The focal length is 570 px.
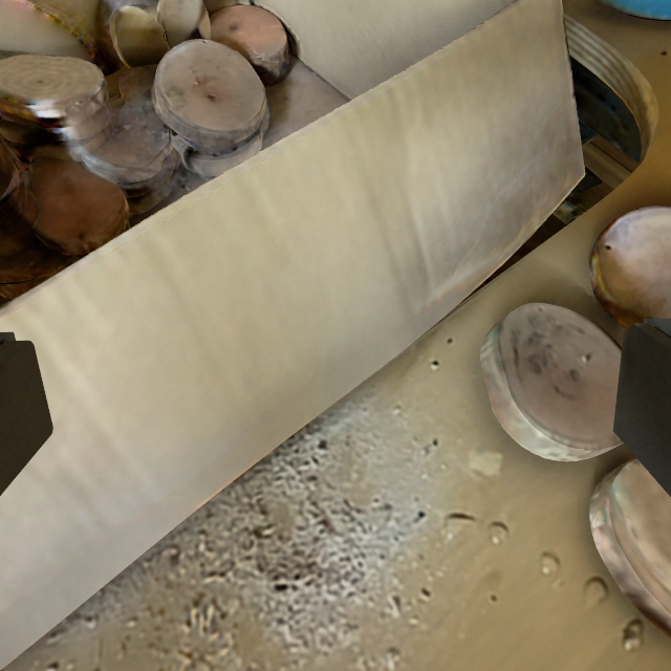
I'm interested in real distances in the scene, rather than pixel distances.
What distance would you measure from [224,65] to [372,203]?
22.5 cm

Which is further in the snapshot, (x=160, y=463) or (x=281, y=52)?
(x=281, y=52)

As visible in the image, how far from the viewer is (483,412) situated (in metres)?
0.230

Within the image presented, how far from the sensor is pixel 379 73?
0.373m

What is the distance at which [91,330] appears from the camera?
16.8cm

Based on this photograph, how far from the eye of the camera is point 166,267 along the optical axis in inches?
6.80

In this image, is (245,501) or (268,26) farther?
(268,26)

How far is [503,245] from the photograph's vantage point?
9.86 inches

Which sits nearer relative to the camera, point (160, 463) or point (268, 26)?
point (160, 463)

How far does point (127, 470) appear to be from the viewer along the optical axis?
7.09 inches

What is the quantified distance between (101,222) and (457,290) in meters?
0.200

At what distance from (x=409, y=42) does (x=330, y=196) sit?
0.182 meters

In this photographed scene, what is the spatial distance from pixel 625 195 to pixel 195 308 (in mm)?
223

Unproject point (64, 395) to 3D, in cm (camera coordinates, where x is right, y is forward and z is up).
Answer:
(-8.0, 16.8, -1.8)

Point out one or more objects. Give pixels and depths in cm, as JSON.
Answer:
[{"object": "large branch slice", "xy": [88, 135], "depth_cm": 32.8}, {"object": "large wooden disc", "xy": [560, 384], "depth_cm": 21.5}]

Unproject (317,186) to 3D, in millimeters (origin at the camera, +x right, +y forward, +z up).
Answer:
(-6, 193, 50)

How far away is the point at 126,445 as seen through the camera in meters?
0.178

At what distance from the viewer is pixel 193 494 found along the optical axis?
191 mm
